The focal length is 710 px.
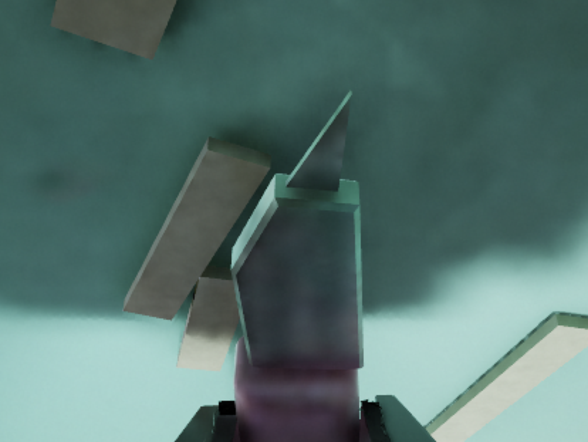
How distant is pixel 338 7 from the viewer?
2.61 inches

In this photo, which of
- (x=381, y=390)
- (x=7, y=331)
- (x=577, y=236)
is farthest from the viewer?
(x=381, y=390)

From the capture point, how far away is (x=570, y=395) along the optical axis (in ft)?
0.46

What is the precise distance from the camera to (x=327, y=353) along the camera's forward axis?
0.08m

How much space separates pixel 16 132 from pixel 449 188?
0.168 ft

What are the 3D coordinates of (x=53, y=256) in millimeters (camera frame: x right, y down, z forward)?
(-34, 5, 99)

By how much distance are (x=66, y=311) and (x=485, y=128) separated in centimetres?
7.0

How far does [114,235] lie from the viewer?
95 millimetres

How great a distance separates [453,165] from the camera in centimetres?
8.4

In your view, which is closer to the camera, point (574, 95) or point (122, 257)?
point (574, 95)

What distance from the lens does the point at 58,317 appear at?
0.370 ft

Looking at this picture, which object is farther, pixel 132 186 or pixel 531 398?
pixel 531 398

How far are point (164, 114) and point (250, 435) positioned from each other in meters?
0.04

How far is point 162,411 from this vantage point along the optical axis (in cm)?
14.4

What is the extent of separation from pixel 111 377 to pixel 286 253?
3.11 inches

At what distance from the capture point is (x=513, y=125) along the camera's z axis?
0.260ft

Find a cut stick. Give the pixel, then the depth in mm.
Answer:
[502, 394], 132 mm

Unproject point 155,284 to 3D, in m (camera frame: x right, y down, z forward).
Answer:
(-0.020, 0.009, 0.100)

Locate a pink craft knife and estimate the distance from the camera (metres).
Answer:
[276, 371], 0.081 metres
